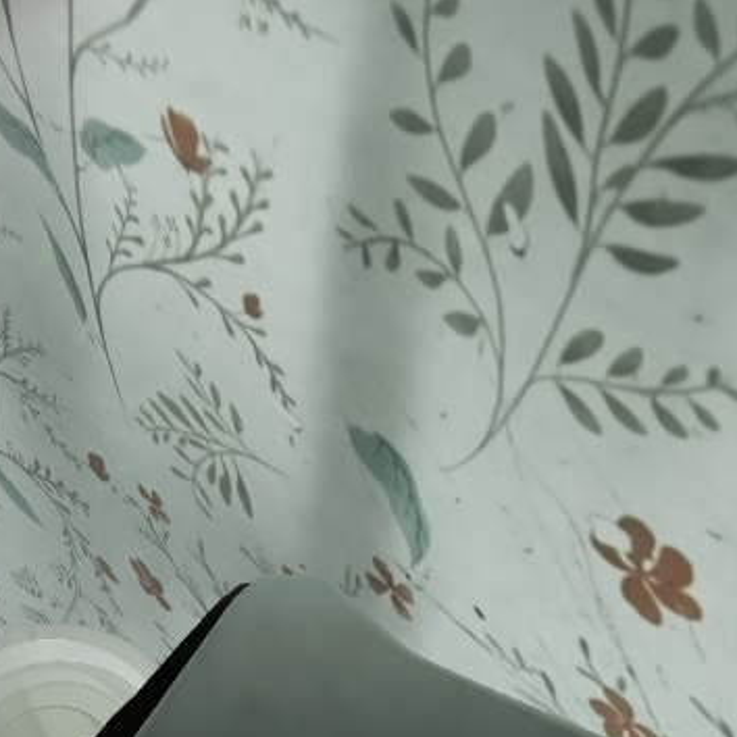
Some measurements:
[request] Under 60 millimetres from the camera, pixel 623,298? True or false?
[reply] False
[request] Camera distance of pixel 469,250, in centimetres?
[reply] Approximately 14.4 centimetres.
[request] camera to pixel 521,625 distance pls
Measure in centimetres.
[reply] Pixel 521,625 sits about 18.6 centimetres away.
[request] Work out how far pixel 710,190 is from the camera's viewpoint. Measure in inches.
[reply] 4.4 inches.
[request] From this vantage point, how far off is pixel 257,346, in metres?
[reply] Around 0.201 metres.
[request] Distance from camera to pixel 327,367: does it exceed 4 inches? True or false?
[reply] True
